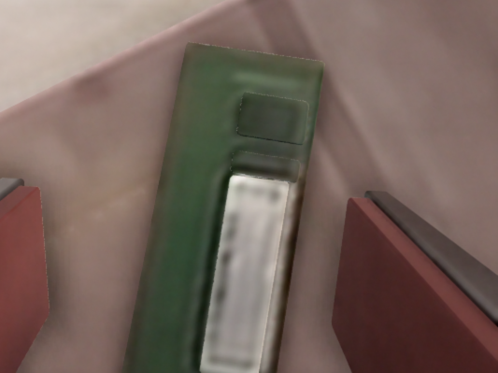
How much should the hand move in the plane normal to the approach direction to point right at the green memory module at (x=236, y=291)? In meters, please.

0.008 right, 0.013 down

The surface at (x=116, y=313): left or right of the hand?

left

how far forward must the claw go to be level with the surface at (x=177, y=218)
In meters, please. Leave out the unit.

0.018

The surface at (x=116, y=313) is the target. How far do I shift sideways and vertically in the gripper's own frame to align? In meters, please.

0.016 left, 0.018 down

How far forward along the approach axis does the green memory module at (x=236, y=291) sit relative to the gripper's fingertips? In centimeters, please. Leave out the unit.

1.2

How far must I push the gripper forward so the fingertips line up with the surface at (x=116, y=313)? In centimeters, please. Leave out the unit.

1.2

